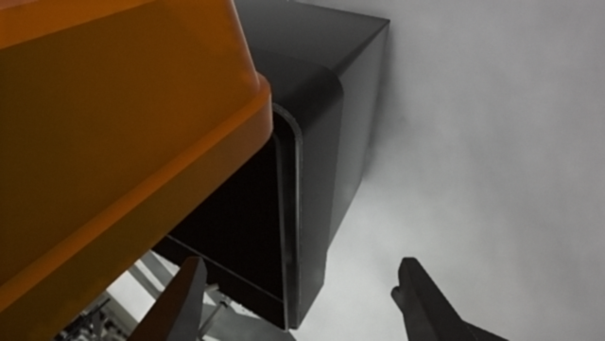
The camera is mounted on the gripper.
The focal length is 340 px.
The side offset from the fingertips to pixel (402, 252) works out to 10.5 centimeters right.
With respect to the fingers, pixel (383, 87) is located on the right.
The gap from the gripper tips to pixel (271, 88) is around 6.4 centimeters.
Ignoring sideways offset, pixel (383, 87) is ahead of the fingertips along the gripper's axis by 16.7 centimeters.
